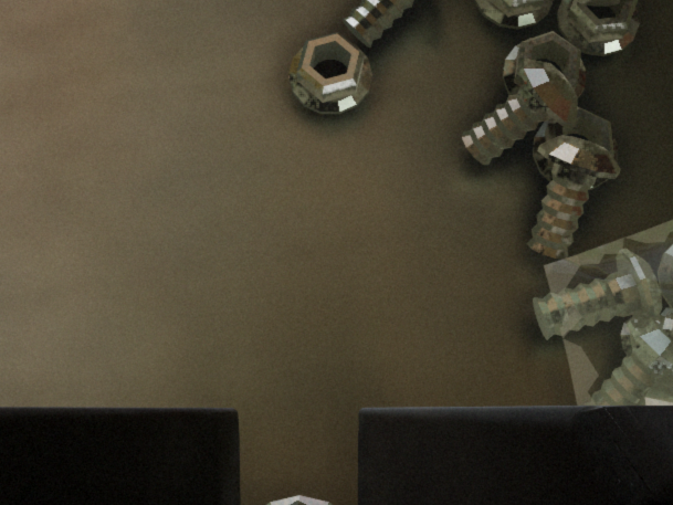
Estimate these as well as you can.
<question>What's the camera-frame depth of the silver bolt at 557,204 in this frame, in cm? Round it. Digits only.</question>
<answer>15</answer>
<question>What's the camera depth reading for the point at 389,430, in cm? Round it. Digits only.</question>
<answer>6</answer>
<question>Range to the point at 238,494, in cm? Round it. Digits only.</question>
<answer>10</answer>
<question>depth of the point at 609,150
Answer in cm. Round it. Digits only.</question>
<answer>15</answer>
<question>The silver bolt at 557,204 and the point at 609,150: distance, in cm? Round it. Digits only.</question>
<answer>1</answer>
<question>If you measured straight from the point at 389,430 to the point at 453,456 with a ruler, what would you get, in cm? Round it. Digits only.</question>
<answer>2</answer>
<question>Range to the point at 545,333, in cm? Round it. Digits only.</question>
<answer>15</answer>
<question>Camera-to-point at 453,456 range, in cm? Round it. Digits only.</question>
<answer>4</answer>
